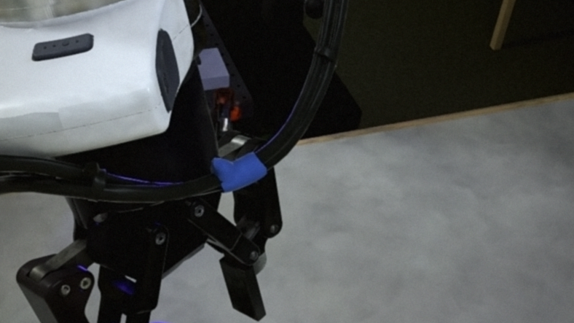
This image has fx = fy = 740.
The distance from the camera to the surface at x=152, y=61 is 250 mm.
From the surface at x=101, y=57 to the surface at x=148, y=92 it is 24 mm.
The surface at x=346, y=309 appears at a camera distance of 728 mm.
